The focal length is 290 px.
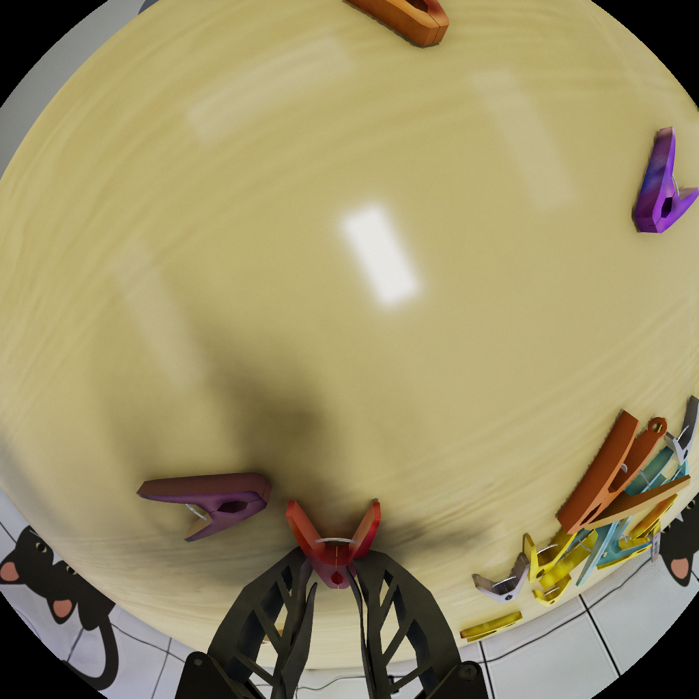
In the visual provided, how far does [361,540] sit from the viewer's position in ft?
0.279

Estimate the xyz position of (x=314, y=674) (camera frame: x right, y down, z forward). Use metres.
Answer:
(-0.044, 0.405, 0.199)

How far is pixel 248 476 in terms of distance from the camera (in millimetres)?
83

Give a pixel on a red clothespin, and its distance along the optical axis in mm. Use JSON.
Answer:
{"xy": [325, 555], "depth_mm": 92}

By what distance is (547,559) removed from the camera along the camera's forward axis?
103 millimetres

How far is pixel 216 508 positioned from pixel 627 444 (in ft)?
0.502

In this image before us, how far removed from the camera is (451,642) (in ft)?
0.158

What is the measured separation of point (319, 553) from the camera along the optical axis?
0.089 metres

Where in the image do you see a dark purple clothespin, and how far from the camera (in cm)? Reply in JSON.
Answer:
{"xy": [220, 491], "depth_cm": 7.7}

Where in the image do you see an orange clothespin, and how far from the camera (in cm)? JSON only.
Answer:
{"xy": [581, 506], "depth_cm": 8.6}

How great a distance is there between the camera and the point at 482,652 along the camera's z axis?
16.4cm

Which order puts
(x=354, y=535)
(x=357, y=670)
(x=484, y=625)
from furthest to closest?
(x=357, y=670)
(x=484, y=625)
(x=354, y=535)

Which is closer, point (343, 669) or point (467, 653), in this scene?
point (467, 653)

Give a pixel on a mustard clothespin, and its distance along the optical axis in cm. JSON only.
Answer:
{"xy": [614, 512], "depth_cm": 8.0}

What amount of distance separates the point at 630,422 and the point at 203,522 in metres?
0.171

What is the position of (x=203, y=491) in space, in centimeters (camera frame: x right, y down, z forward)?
(-4.7, 4.5, 7.8)

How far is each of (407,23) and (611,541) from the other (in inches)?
11.22

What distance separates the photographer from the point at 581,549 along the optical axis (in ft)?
0.331

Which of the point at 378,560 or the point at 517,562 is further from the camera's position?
the point at 517,562

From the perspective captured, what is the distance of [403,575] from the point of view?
7.6 cm

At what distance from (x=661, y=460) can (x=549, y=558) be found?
0.285 feet
